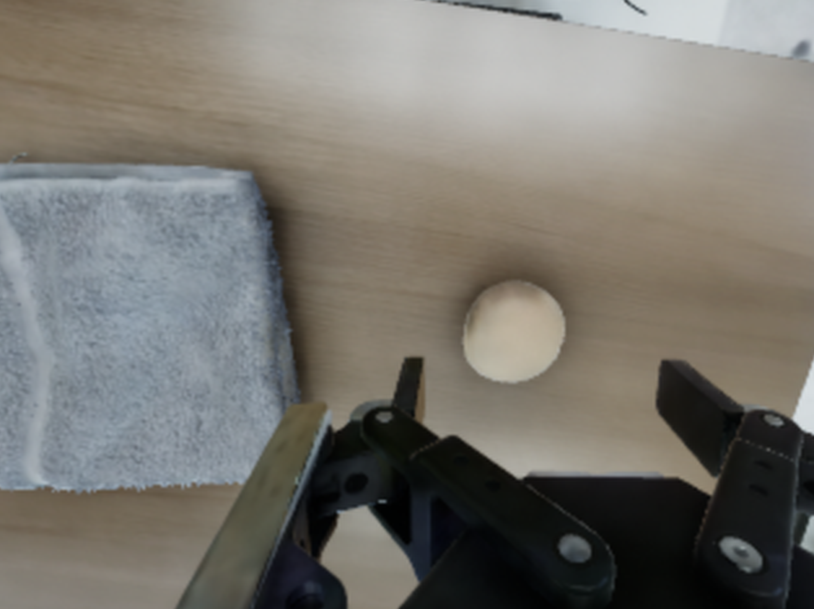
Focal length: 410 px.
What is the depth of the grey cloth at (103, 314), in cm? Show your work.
Physical size ≈ 17.4 cm
Opposite edges: (92, 163), (116, 487)
Apparent size = √((116 - 92)² + (487 - 163)²) = 325 px
Depth = focal length · physical size / apparent size = 410 · 17.4 / 325 = 22.0 cm
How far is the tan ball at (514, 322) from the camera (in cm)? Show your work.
Physical size ≈ 4.8 cm
Opposite edges: (514, 280), (514, 380)
Apparent size = 380 - 280 = 100 px
Depth = focal length · physical size / apparent size = 410 · 4.8 / 100 = 19.7 cm
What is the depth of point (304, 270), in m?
0.222
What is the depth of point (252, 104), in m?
0.204
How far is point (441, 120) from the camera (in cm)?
20.4
